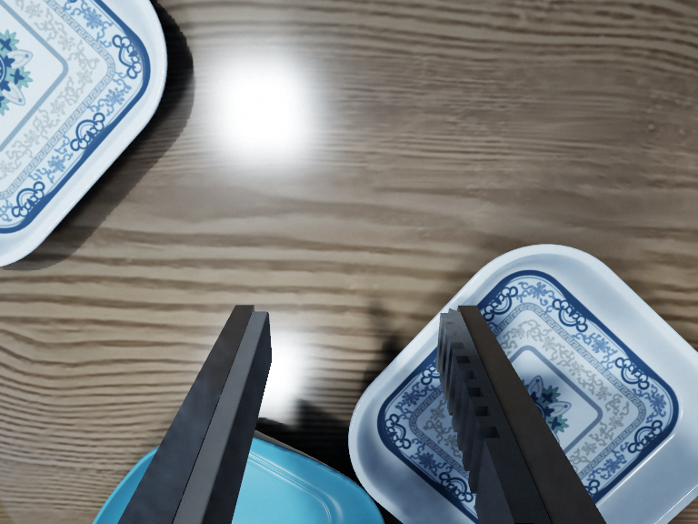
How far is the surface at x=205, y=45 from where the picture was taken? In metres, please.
Approximately 0.22 m.
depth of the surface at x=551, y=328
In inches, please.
Approximately 9 in.
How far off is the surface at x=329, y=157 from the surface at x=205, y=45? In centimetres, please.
Approximately 8 cm.
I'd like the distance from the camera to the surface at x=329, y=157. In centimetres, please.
Approximately 23 cm.
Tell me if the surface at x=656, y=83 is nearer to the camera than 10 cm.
Nope.
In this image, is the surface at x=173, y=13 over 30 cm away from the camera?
Nope.
